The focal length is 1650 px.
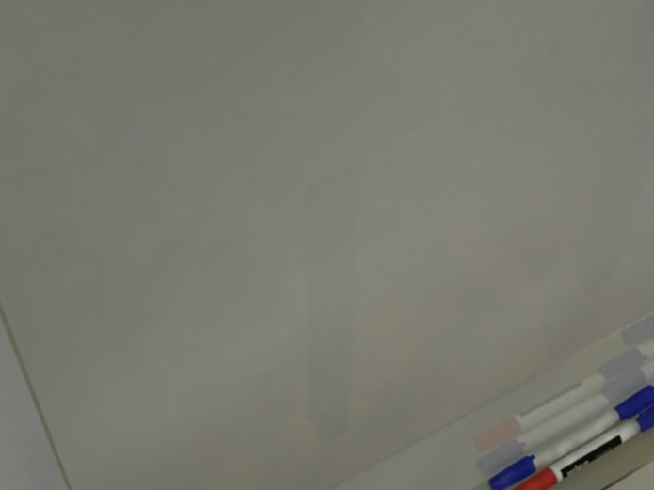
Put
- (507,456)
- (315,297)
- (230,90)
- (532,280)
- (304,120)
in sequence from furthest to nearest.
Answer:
(507,456) → (532,280) → (315,297) → (304,120) → (230,90)

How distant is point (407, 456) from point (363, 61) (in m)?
0.583

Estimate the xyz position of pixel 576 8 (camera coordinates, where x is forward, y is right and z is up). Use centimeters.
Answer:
(88.1, 13.4, 12.7)

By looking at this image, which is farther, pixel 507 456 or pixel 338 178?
pixel 507 456

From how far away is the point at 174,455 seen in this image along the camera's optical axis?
1.067 m

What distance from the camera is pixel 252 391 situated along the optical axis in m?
1.053

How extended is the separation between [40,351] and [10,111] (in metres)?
0.208

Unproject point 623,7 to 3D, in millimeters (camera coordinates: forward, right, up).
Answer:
(910, 165, 132)

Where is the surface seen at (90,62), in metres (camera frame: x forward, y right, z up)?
(0.690, -0.098, 0.076)

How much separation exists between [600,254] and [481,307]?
4.31 inches

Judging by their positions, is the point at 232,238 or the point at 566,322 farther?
the point at 566,322

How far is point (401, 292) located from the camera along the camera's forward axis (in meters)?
1.057

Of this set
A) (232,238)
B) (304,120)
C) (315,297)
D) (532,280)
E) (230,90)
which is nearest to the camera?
(230,90)

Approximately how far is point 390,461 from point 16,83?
2.310 feet

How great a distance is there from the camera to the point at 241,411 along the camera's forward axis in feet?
3.506

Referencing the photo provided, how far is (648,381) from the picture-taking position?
5.046ft

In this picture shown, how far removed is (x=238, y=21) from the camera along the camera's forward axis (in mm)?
723

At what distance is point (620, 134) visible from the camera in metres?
1.047

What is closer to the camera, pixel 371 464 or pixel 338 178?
pixel 338 178

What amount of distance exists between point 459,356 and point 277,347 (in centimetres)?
22.9

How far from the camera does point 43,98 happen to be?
2.270 feet

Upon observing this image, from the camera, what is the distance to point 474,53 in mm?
859

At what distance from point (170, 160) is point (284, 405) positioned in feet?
1.159
